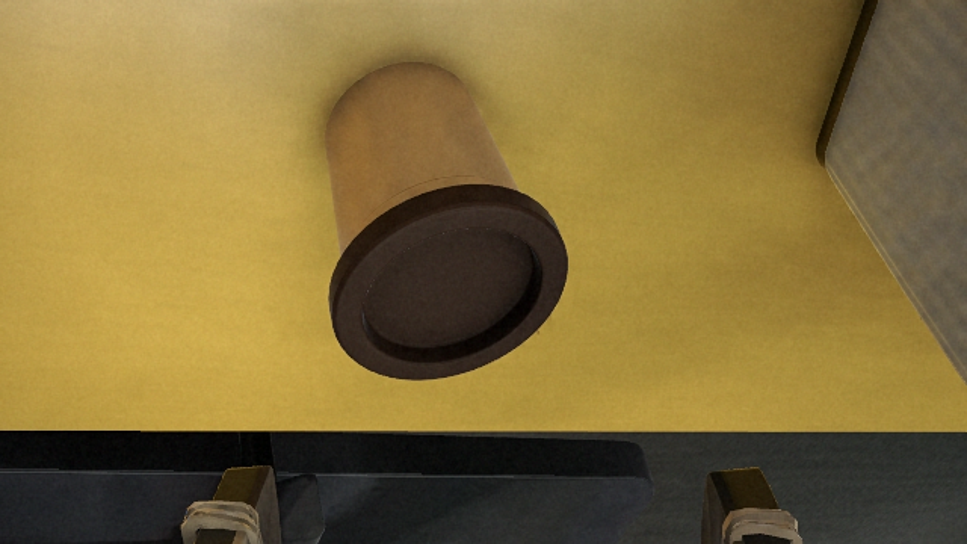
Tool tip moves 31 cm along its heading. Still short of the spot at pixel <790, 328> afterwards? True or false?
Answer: False
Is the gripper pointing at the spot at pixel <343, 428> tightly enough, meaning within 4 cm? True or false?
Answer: False
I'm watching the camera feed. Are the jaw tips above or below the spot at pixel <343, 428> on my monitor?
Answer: Below
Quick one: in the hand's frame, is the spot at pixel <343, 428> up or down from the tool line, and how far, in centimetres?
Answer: down: 7.0
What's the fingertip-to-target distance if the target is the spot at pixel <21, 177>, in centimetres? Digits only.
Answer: 12.8
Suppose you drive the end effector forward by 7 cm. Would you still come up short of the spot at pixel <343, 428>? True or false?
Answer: True
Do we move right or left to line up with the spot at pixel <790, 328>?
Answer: right
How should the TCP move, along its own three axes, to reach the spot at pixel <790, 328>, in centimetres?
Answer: right: 10.0, down: 5.3, forward: 17.0
